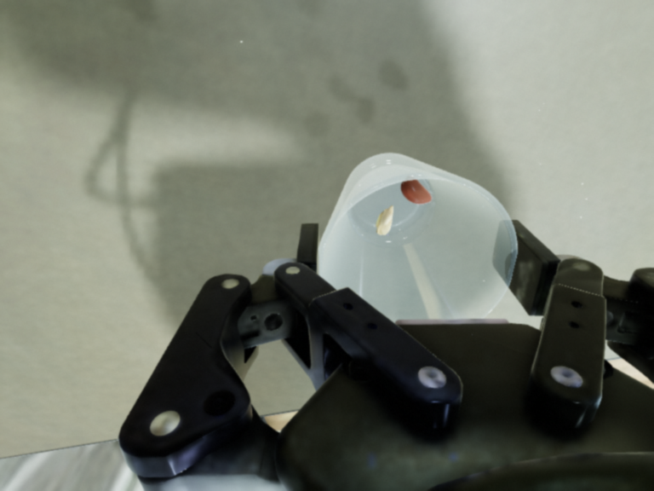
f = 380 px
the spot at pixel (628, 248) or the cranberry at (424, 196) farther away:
the spot at pixel (628, 248)
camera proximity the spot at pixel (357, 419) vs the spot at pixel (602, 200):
the spot at pixel (357, 419)
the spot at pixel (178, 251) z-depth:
26 centimeters
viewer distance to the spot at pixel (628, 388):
8 centimeters
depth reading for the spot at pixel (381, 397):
8 centimeters
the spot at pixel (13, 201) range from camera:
24 centimeters
